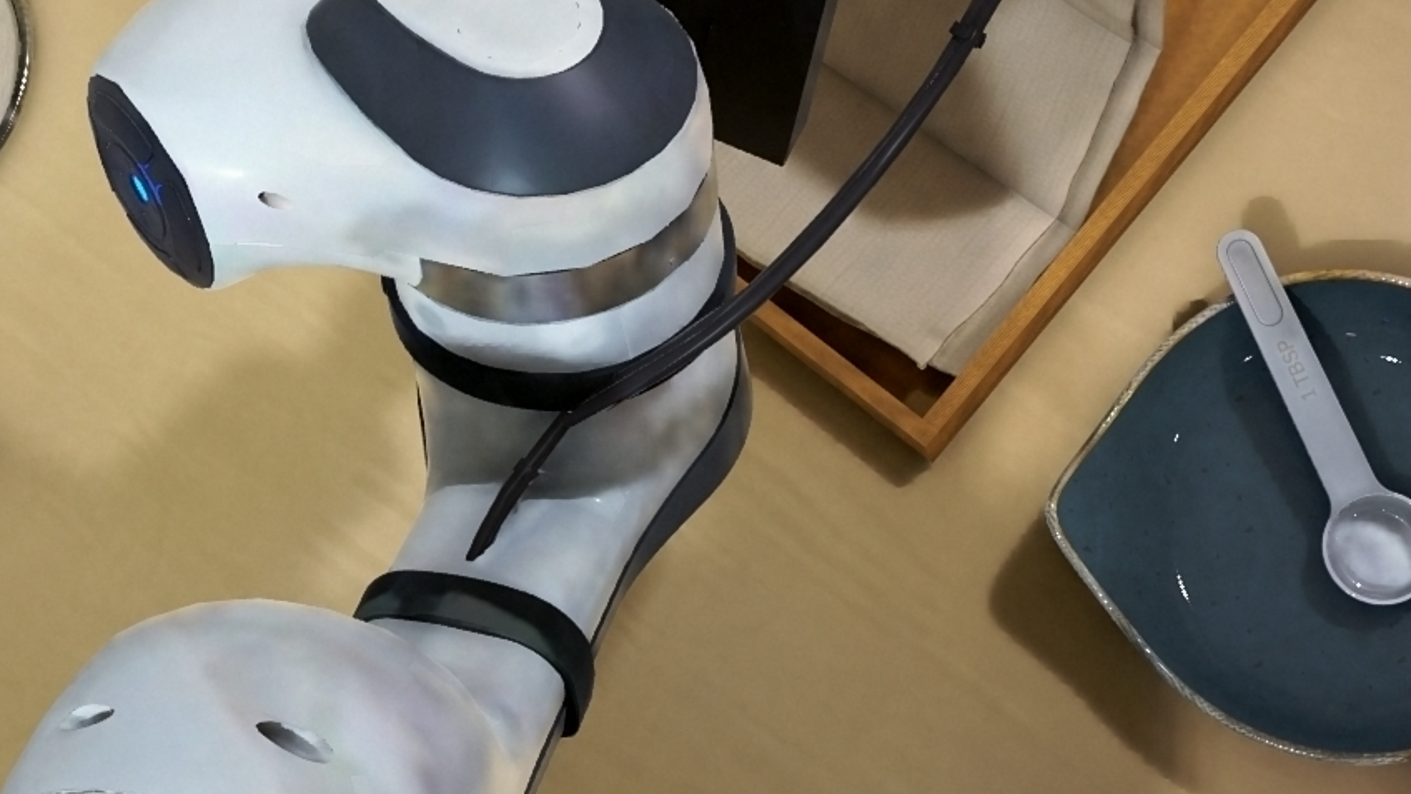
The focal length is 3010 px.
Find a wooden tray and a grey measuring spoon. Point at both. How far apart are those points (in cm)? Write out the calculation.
Wooden tray: at (861, 392), depth ≈ 117.2 cm
Grey measuring spoon: at (1375, 556), depth ≈ 112.0 cm
Difference across the image ≈ 19.5 cm
Depth difference = 117.2 - 112.0 = 5.2 cm
Distance = √(difference across the image² + depth difference²) = √(19.5² + 5.2²) = 20.2 cm
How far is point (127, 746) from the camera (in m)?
0.64
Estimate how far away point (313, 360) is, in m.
1.26
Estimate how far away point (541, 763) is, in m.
0.80
